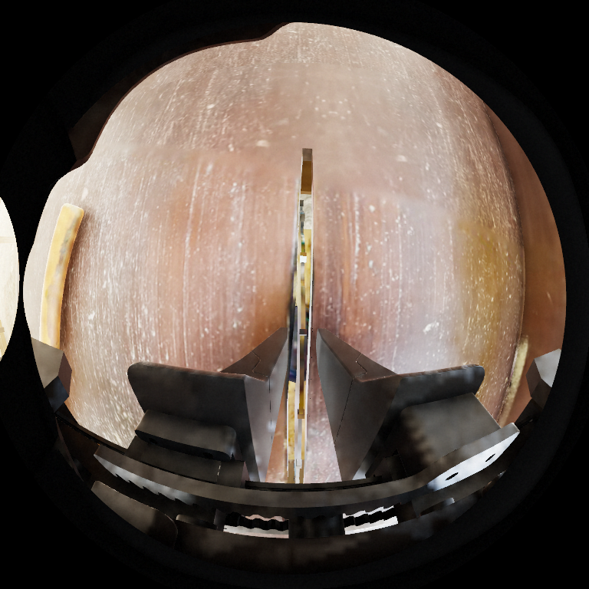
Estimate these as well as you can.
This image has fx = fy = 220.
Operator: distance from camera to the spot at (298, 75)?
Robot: It's 118 millimetres away.
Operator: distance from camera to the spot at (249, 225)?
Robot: It's 122 millimetres away.
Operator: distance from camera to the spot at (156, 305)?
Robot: It's 124 millimetres away.
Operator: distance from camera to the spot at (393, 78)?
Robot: It's 117 millimetres away.
